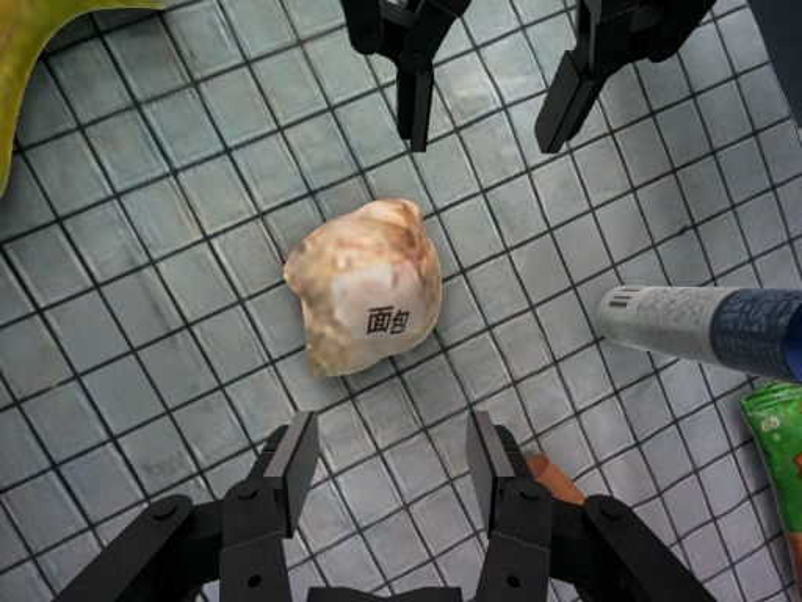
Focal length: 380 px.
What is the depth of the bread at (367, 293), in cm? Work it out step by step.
Physical size ≈ 9.8 cm
Opposite edges: (347, 214), (384, 357)
Size in the image = √((384 - 347)² + (357 - 214)²) = 148 px
Distance from the camera = focal length × physical size / size in the image = 380 × 9.8 / 148 = 25.2 cm
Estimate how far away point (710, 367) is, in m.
0.314
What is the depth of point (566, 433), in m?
0.299
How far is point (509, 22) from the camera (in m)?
0.275
